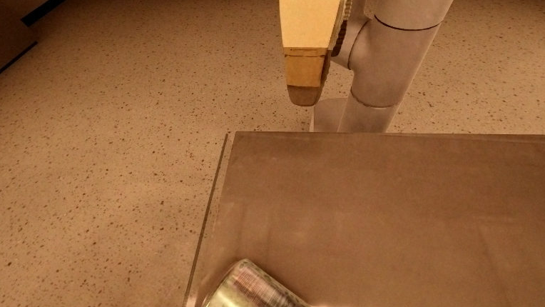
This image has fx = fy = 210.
From the lens, point (459, 102) is about 143 cm away.
Measured from the camera, point (14, 249) is 115 cm away.
The distance from point (41, 225) to point (213, 233) is 163 cm.
From the camera's viewpoint, the farther of point (41, 225) and point (213, 233) is point (41, 225).
The z-distance from the camera to point (191, 85) is 179 cm.
Point (281, 0) sits 15 cm from the camera.
